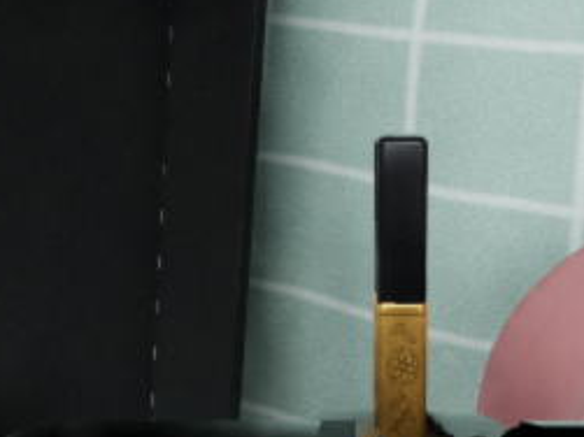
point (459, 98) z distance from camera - 21.1 cm
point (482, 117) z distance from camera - 20.9 cm
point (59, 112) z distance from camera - 27.3 cm
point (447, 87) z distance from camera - 21.2 cm
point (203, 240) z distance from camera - 22.1 cm
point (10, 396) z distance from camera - 30.4 cm
